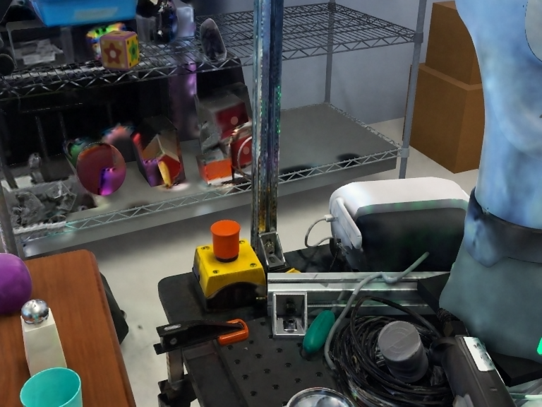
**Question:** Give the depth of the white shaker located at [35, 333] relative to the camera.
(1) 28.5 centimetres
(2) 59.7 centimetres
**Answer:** 2

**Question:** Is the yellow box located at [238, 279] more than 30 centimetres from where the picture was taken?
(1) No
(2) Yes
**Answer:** 2

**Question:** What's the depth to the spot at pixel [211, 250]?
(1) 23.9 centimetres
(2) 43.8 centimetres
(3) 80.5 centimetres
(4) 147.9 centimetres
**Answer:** 3

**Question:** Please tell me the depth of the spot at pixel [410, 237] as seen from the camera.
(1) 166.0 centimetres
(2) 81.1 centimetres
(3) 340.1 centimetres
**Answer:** 2

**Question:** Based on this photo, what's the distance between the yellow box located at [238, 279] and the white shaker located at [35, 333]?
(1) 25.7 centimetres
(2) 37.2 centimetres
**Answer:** 1

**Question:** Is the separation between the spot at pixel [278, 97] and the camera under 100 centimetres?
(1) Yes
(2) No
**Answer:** 1

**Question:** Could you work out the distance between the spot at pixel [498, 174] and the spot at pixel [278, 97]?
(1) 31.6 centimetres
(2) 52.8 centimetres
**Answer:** 1

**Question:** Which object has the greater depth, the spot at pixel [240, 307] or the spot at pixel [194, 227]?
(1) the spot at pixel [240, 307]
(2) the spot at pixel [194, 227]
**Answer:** 2

